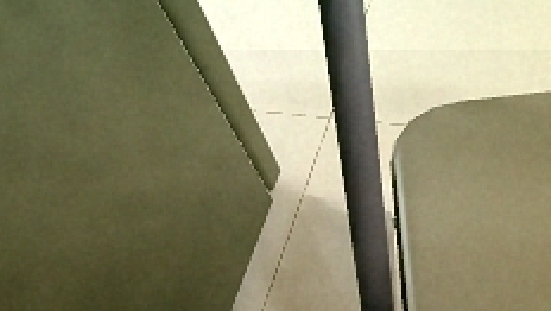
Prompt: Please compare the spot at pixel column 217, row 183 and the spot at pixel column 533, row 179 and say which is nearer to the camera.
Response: The spot at pixel column 533, row 179.

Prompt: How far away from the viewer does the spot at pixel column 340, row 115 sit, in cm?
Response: It's 23.2 centimeters away.

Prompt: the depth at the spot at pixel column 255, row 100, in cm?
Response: Estimated at 101.3 centimeters.

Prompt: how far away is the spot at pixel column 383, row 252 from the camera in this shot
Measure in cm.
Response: I'd estimate 27.0 centimeters.

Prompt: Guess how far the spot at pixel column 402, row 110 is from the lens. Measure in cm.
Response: Roughly 89.7 centimeters.

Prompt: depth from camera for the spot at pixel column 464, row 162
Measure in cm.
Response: Depth: 30.4 centimeters.

